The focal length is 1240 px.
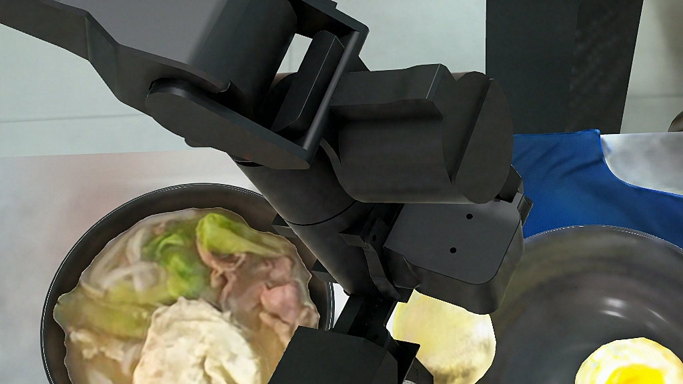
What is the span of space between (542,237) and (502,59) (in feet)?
2.776

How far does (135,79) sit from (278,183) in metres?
0.084

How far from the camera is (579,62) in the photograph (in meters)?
1.533

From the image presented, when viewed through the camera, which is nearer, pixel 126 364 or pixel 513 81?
pixel 126 364

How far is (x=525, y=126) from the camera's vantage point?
5.629 feet

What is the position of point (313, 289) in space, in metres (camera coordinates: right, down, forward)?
(-0.019, 0.067, 0.849)

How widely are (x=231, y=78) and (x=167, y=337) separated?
34.4 cm

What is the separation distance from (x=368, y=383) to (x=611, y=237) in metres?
0.284

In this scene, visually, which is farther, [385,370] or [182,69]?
[385,370]

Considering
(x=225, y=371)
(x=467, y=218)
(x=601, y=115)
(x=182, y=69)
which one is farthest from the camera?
(x=601, y=115)

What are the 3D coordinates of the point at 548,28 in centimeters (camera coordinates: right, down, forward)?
(25.1, -19.8, 150.2)

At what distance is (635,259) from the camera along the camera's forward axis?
2.720 ft

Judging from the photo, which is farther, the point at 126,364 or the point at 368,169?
the point at 126,364

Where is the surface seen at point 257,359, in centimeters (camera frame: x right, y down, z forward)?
(-5.5, 11.0, 81.1)

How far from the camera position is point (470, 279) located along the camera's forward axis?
1.898ft

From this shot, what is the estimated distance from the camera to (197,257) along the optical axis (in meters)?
0.848

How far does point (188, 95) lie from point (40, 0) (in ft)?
0.253

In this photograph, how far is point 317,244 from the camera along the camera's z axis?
60.7 cm

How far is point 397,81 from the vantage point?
521mm

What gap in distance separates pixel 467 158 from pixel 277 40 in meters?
0.097

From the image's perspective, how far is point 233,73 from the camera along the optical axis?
0.515 m

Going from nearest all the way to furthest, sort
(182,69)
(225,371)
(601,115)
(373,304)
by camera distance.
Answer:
1. (182,69)
2. (373,304)
3. (225,371)
4. (601,115)

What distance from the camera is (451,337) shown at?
2.264 ft
